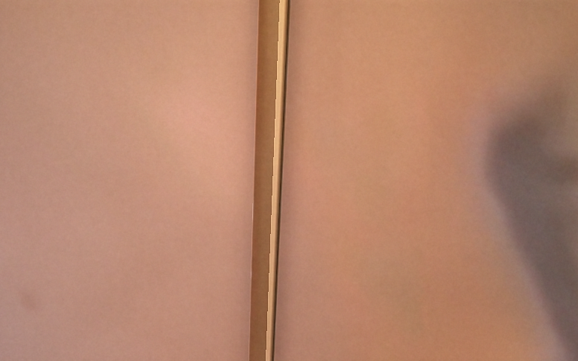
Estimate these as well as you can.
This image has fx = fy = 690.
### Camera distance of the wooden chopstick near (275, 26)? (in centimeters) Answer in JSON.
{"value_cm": 11.6}

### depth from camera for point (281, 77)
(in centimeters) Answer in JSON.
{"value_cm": 12.0}

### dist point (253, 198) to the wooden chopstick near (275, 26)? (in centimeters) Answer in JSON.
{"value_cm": 3.2}

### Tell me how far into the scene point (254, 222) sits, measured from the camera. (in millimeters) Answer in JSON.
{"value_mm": 129}

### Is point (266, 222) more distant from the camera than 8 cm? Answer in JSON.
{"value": true}

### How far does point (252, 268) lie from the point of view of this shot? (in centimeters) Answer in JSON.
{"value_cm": 13.3}

